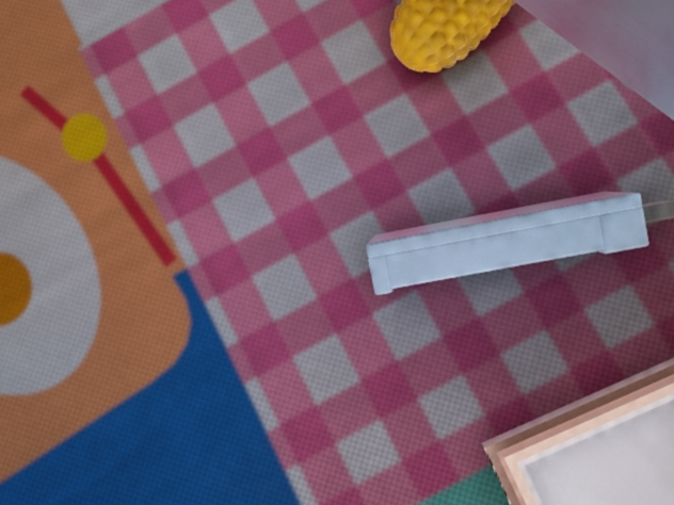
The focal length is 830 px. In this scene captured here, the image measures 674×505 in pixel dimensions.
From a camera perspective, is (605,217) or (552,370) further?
(552,370)

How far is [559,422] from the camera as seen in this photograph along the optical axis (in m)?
0.20

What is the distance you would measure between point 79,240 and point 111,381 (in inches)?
1.95

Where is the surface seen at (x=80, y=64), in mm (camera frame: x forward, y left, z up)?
(294, 90, 66)

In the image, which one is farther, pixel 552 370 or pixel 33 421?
pixel 33 421

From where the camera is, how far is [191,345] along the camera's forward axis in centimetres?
27.0

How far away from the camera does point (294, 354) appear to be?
0.868 ft

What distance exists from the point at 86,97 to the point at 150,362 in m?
0.10

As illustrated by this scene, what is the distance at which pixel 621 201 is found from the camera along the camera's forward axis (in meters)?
0.21

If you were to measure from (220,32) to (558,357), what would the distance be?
15.6 cm

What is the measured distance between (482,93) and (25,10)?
0.17m

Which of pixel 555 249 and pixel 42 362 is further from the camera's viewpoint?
pixel 42 362

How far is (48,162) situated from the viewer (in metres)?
0.29

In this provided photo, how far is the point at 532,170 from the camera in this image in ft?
0.86

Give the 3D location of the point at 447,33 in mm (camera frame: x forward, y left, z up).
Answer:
(253, -34, 67)

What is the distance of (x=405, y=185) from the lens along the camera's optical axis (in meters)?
0.27

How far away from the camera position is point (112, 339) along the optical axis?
0.27m
